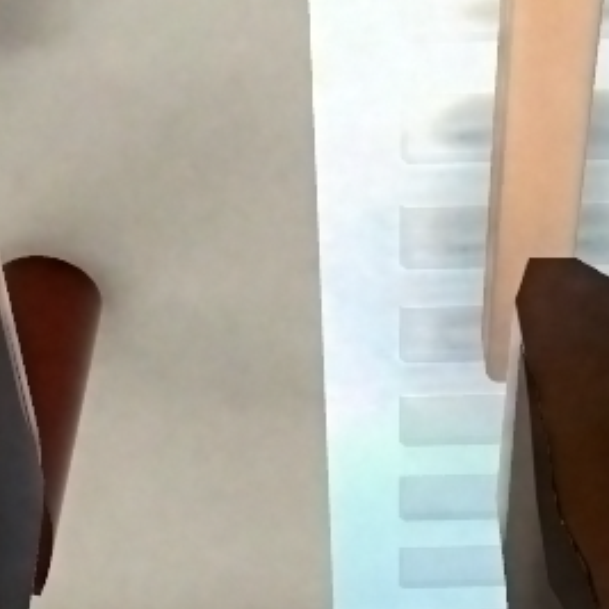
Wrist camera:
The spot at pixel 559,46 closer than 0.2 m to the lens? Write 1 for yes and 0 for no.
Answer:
1
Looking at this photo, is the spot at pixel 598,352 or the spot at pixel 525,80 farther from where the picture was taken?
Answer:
The spot at pixel 525,80 is the farther one.
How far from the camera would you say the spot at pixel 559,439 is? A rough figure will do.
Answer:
It's roughly 0.09 m from the lens.
